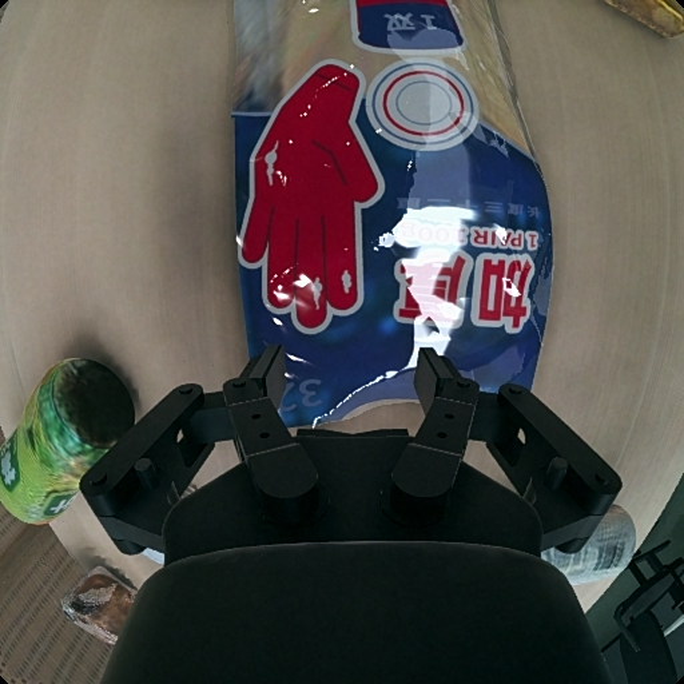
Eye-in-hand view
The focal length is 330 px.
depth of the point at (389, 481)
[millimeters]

69 mm

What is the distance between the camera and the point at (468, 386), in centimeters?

10.7 cm

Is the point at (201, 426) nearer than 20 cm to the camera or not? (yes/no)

yes

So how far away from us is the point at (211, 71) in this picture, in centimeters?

11.8 cm

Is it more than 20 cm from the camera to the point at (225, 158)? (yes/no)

no

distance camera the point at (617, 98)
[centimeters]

11.0 cm

